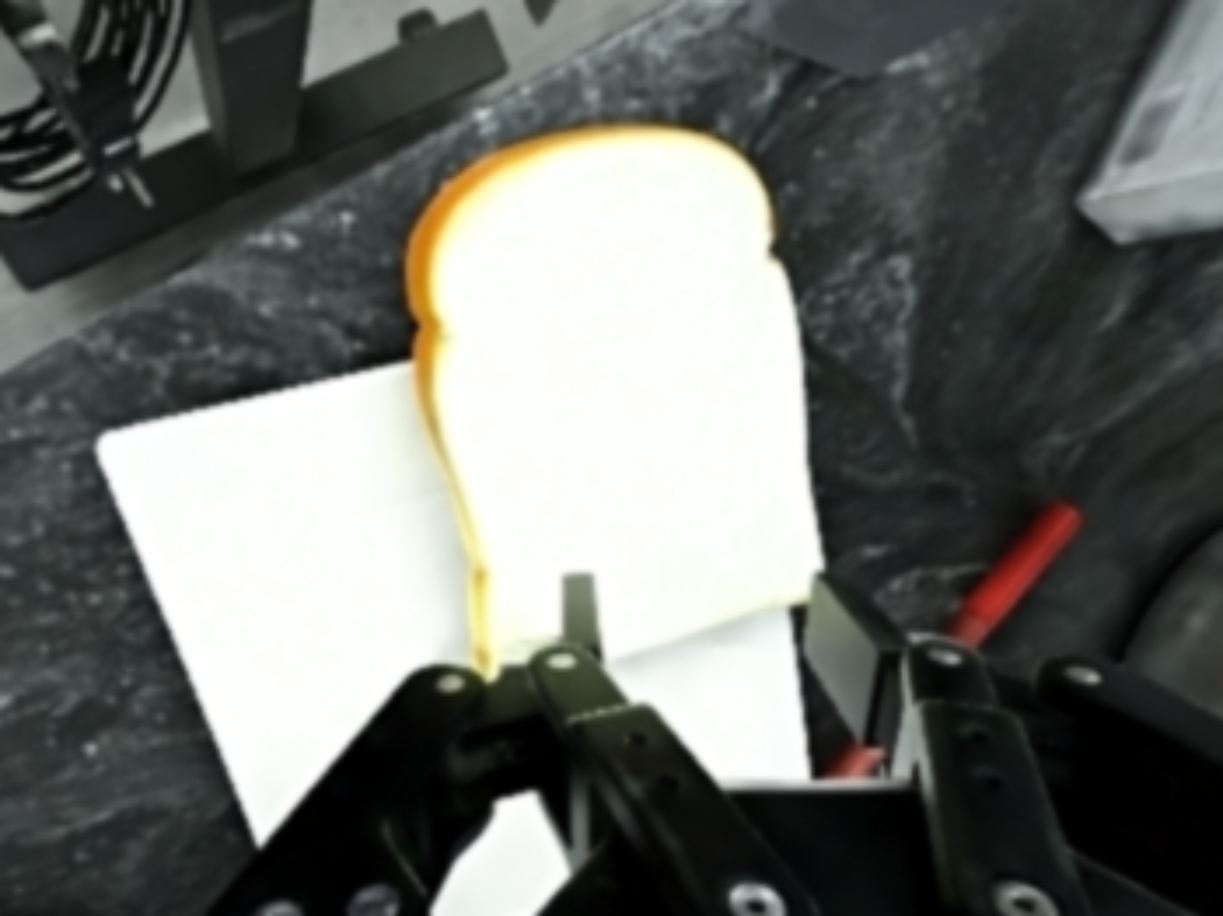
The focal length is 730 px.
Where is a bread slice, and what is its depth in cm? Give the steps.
Position in the image: (620, 417)
Endpoints: (559, 133), (666, 642)
Size in the image = sqrt((666 - 559)^2 + (642 - 133)^2) = 520 px
Physical size: about 13.1 cm
Depth = focal length * physical size / size in the image = 730 * 13.1 / 520 = 18.4 cm
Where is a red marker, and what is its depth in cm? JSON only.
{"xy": [990, 592], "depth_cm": 28.3}
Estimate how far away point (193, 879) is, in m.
0.224
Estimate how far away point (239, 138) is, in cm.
70.9
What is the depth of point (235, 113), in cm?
63.6
